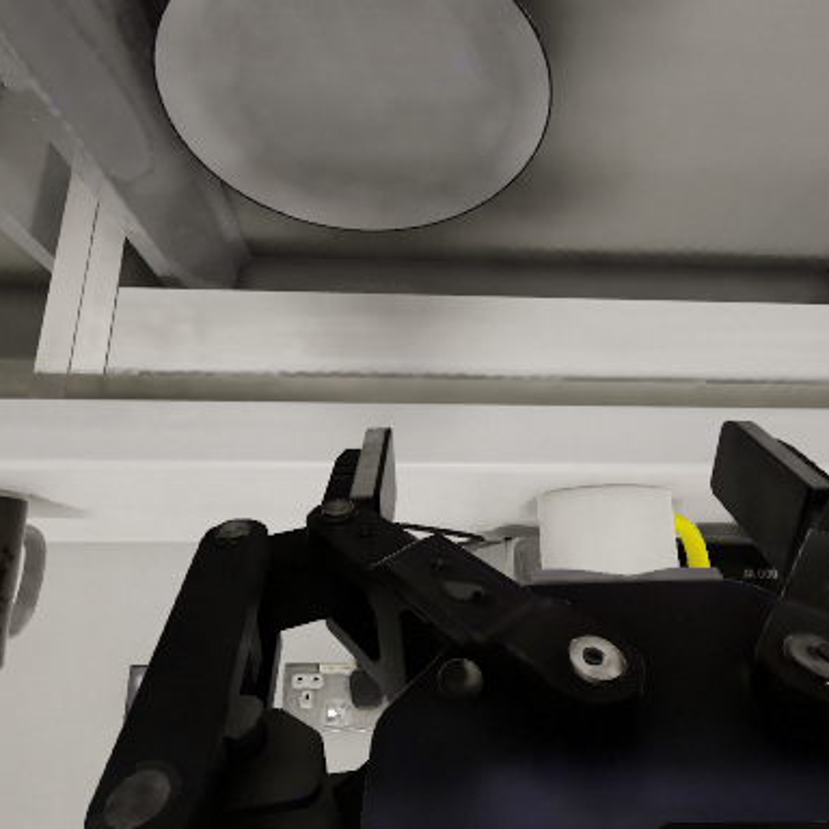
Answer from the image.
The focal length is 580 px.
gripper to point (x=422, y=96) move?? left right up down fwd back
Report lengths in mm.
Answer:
39mm to the left, 104mm up and 192mm forward
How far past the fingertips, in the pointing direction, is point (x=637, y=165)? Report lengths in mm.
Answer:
approximately 243mm
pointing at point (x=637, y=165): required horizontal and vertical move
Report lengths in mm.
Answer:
94mm to the right and 71mm up
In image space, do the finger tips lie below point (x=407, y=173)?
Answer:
yes
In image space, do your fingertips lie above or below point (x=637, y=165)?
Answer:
below
